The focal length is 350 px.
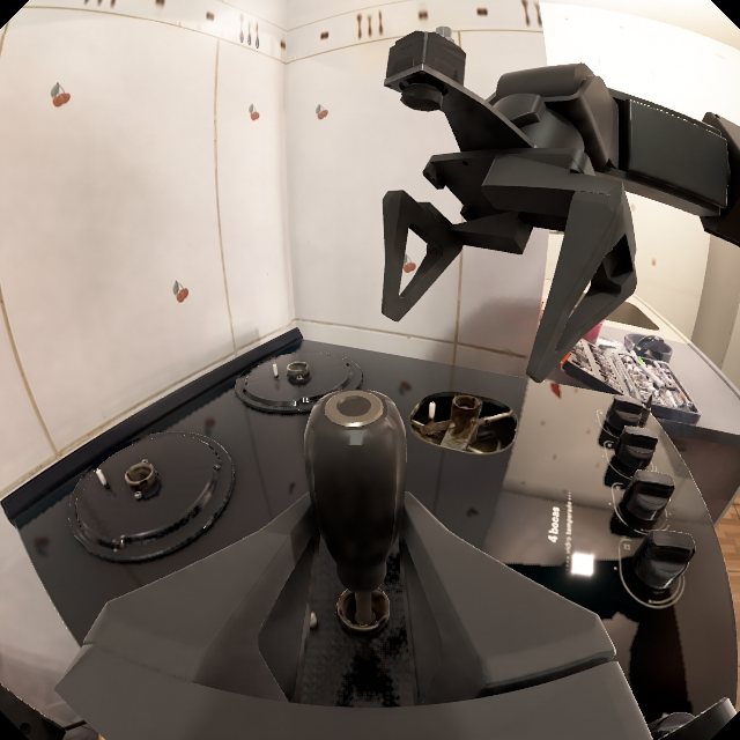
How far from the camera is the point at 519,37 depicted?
318 millimetres

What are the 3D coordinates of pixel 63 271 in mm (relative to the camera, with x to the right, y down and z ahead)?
(-344, -111, 269)

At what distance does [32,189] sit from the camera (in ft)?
0.671

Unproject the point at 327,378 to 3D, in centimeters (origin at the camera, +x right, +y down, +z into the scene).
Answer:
(-5.1, 1.1, 41.9)

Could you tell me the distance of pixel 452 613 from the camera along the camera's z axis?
0.131 feet

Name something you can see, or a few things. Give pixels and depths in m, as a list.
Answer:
- black stove knob (651,560): 0.145 m
- burner stem (464,421): 0.338 m

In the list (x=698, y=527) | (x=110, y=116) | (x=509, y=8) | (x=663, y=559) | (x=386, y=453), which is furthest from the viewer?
(x=509, y=8)

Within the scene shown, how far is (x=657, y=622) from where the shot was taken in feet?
0.394

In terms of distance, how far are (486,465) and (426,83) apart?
27.6cm

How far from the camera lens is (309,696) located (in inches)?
4.36

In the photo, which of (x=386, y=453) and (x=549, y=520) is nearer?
(x=386, y=453)

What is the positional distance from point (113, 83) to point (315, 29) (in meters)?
0.401

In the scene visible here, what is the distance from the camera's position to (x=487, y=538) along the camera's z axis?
0.691 feet

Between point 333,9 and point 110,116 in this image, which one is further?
point 333,9

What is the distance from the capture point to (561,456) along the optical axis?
0.930 ft

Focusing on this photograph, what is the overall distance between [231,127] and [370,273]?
1.153 feet

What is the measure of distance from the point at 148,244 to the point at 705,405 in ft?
3.064

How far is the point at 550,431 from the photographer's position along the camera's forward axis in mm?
320
